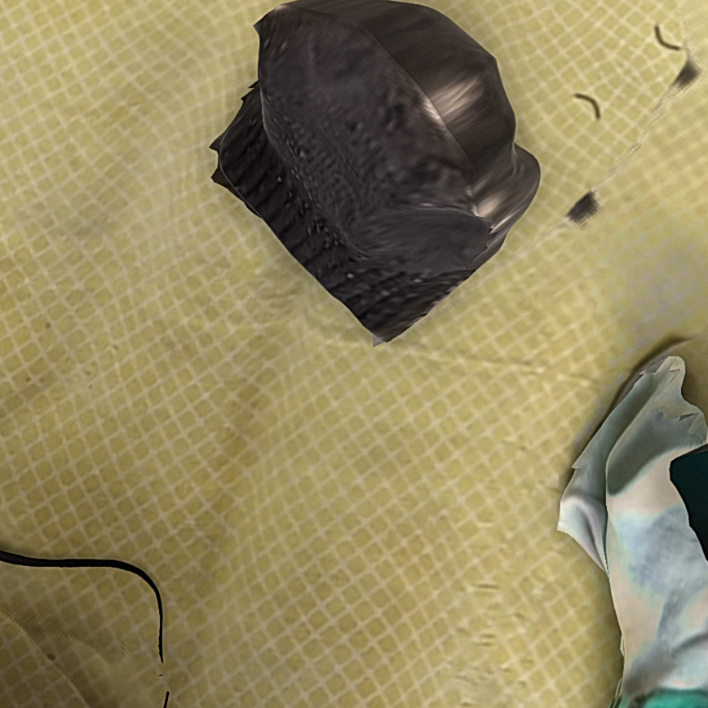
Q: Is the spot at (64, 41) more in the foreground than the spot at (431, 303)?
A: No
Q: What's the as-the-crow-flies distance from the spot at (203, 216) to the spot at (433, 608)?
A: Approx. 5 inches
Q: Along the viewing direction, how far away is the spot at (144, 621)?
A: Approx. 8 inches
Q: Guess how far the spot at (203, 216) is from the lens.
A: Approx. 8 inches
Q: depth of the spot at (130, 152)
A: Approx. 8 inches
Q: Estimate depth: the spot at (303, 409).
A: Approx. 8 inches
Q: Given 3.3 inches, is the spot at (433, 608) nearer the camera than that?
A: No
